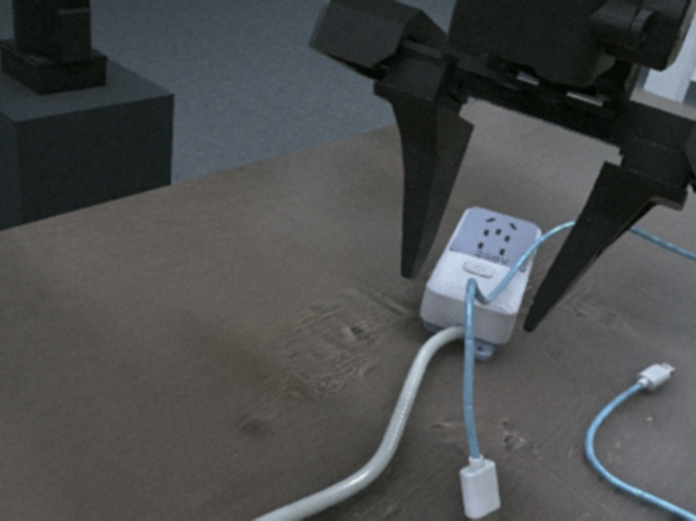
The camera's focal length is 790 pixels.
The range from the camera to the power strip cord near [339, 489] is 30 cm.
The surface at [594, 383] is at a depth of 41 cm.
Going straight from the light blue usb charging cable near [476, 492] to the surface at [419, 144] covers 14 cm.
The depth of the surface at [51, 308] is 40 cm.
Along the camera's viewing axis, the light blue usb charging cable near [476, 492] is 30 cm out.
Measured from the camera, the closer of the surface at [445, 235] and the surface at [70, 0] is the surface at [445, 235].
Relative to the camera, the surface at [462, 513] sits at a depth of 32 cm.
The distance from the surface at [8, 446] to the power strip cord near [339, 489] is 13 cm.
